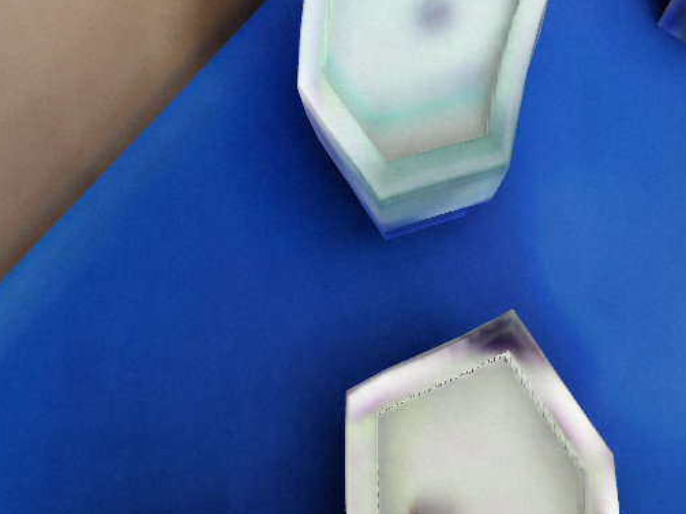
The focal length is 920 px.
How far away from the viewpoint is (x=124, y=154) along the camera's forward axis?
0.18m

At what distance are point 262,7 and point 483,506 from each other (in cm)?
11.4

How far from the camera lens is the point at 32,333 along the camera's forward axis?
0.18 m

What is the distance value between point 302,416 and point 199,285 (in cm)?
3.2

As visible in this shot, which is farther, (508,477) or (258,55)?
(258,55)

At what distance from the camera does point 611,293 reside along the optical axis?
17.3 cm

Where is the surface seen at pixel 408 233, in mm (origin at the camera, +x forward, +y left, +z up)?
(177, -13, 4)

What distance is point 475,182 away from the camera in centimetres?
13.2

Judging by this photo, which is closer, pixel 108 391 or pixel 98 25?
pixel 98 25

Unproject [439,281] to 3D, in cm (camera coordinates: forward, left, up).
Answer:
(17.5, -1.9, -0.5)

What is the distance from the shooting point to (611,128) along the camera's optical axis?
17.8cm

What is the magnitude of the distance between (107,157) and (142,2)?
37 mm

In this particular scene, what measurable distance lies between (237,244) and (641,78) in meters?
0.09

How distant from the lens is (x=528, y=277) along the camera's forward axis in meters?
0.17

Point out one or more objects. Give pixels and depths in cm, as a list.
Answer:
- silvery hexagonal block (502, 476): 11.9 cm

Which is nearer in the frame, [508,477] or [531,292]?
[508,477]

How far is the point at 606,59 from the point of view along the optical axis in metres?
0.18

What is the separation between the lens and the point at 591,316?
0.564 feet
